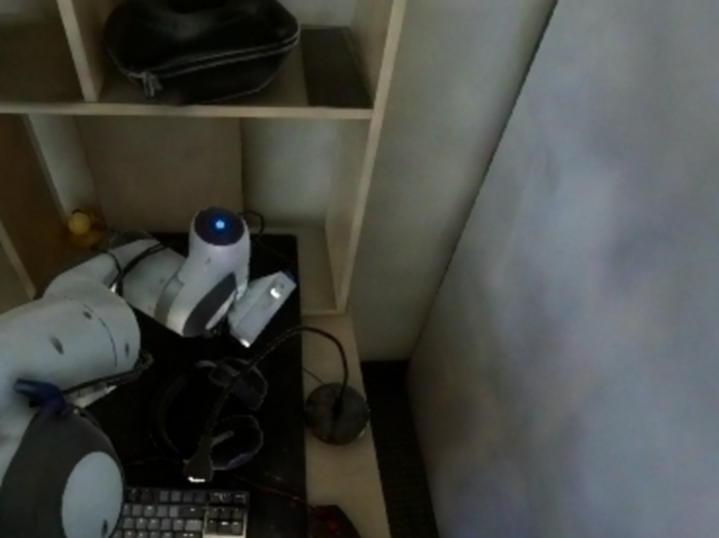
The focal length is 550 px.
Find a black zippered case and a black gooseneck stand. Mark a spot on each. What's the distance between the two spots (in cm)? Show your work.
Black zippered case: pixel (176, 38), depth ≈ 67.0 cm
Black gooseneck stand: pixel (320, 406), depth ≈ 101.9 cm
Gap in the image plane ≈ 53.8 cm
Depth gap = 101.9 − 67.0 = 34.9 cm
Distance = √(gap in the image plane² + depth gap²) = √(53.8² + 34.9²) = 64.1 cm
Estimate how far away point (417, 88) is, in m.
1.089
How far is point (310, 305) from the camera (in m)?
1.167
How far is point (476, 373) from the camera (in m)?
1.339
